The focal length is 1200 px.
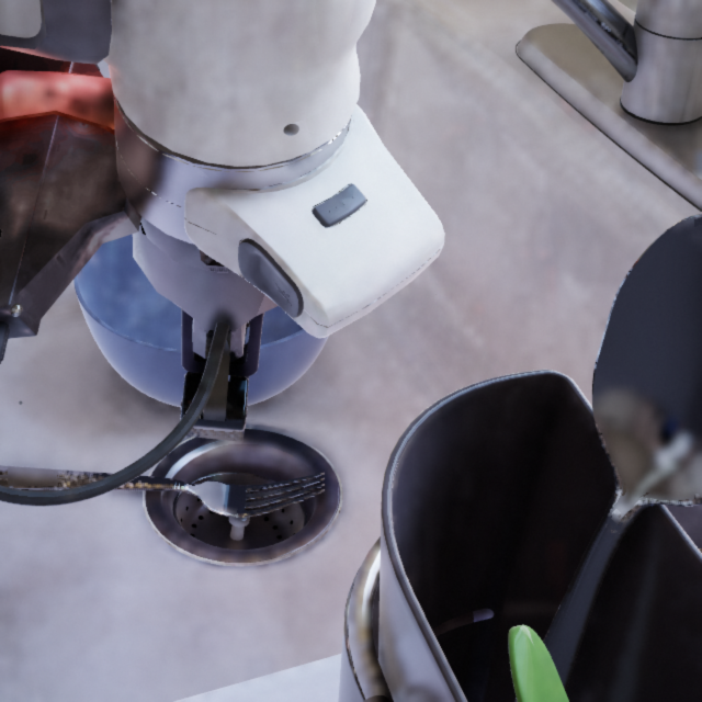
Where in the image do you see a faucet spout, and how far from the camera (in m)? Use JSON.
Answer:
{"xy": [613, 37], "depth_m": 0.613}

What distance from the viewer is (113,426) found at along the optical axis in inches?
28.96

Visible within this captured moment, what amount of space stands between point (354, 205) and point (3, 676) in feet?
1.031

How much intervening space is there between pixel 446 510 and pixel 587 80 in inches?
18.60

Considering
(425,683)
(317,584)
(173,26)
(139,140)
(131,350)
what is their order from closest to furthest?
(425,683) < (173,26) < (139,140) < (317,584) < (131,350)

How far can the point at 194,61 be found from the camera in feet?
1.187

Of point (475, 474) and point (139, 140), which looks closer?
point (475, 474)

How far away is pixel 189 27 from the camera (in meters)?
0.351

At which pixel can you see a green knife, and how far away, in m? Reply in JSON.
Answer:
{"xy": [536, 687], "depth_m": 0.152}

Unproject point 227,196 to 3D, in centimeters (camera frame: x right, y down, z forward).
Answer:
(-4.2, -5.2, 40.6)

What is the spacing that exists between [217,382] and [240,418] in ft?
0.060

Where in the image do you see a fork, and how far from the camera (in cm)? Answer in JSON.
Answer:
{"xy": [208, 491], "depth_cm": 70.2}

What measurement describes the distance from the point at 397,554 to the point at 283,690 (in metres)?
0.160

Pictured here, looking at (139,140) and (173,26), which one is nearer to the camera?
(173,26)

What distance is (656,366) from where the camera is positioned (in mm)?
210

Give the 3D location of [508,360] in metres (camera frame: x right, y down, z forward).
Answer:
(0.094, 0.006, 0.713)

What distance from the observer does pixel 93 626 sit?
61.1 cm

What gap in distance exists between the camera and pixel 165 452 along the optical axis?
1.340 feet

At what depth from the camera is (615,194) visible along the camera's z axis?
1.988ft

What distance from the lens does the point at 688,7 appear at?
58.9cm
